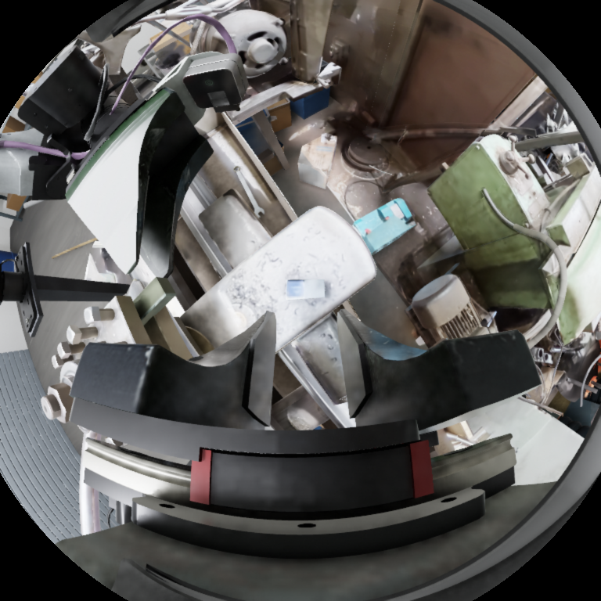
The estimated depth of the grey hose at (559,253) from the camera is 10.9 in.
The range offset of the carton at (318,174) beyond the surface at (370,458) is 47.2 in.
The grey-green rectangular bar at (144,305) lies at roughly 5.0 in from the camera.
